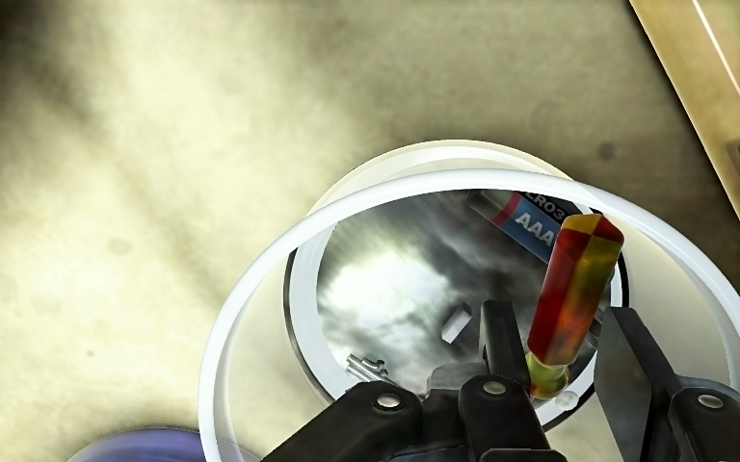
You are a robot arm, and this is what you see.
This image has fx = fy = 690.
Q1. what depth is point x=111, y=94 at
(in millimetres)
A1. Depth: 194 mm.

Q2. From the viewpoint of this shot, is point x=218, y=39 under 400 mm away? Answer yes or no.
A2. yes

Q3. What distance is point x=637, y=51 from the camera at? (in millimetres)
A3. That's 178 mm.

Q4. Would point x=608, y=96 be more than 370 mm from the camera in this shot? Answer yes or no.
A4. no

